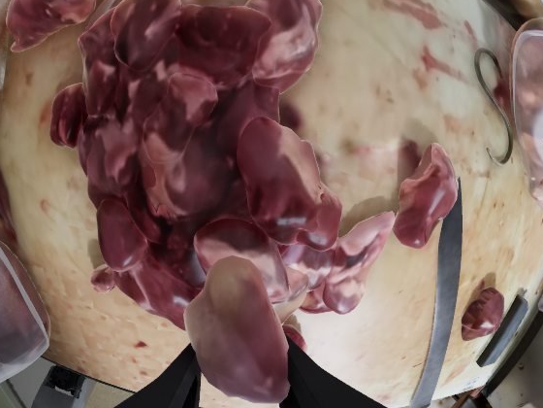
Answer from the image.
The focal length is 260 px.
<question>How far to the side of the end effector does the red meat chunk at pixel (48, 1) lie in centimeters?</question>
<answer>11.8 cm to the left.</answer>
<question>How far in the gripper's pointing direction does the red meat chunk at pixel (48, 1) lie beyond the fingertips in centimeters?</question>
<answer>5.0 cm.</answer>
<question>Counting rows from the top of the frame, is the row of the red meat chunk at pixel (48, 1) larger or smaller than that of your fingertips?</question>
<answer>Smaller.</answer>
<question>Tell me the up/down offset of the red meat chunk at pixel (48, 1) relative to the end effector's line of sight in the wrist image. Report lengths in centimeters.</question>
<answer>18.4 cm up.</answer>
